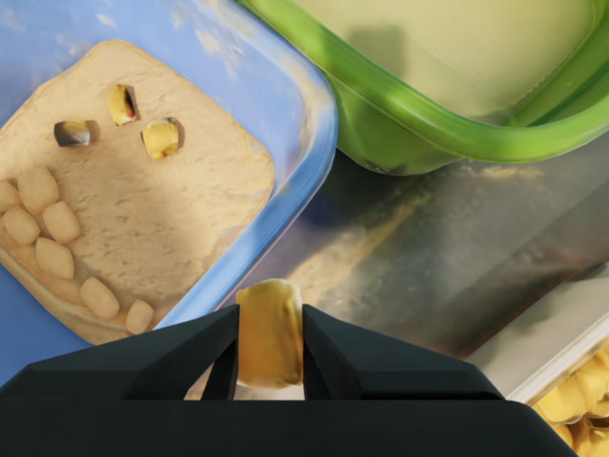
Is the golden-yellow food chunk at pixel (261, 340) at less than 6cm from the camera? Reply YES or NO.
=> NO.
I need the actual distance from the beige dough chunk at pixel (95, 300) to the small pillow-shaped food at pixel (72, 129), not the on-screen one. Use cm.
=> 14.3
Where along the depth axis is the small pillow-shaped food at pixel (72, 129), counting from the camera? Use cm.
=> 24.5
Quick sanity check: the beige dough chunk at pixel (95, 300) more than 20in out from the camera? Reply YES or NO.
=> NO.
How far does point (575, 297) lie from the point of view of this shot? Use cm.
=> 24.1
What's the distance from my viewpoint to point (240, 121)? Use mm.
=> 272
